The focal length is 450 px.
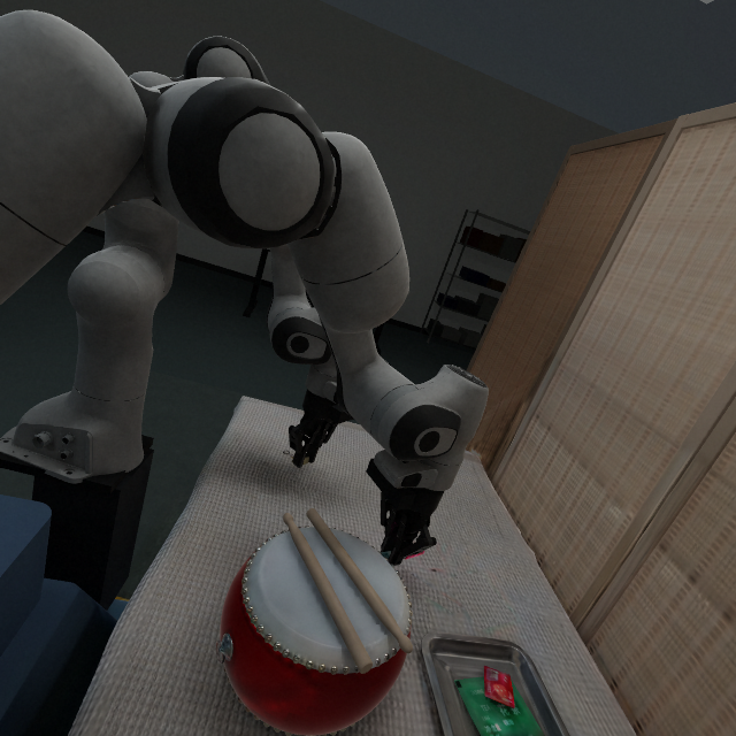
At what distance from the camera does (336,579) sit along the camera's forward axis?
56.6cm

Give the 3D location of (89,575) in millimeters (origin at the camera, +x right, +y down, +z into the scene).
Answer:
(-515, 383, 828)

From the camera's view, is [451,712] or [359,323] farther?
[451,712]

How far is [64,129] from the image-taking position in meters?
0.251

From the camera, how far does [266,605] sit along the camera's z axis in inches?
19.72

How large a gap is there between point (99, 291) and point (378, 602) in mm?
539

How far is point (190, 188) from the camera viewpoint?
0.266 meters

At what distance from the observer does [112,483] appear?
0.757 m

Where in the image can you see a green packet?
(470, 694)

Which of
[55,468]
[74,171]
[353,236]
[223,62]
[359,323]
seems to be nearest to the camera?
[74,171]

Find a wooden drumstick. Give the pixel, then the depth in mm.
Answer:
[353, 646], 467 mm

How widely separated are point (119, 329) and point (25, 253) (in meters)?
0.418

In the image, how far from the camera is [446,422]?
58.4cm

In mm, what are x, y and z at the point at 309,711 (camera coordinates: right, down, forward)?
(-60, 357, 466)

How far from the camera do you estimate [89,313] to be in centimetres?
61.8

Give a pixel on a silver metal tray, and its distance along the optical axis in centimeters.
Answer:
(441, 667), 64.8 centimeters

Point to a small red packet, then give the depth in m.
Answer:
[492,681], 0.636 m

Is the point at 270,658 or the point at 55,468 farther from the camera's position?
the point at 55,468

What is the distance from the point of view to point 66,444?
0.747m

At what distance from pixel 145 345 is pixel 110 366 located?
0.060m

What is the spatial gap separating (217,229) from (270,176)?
4.8cm
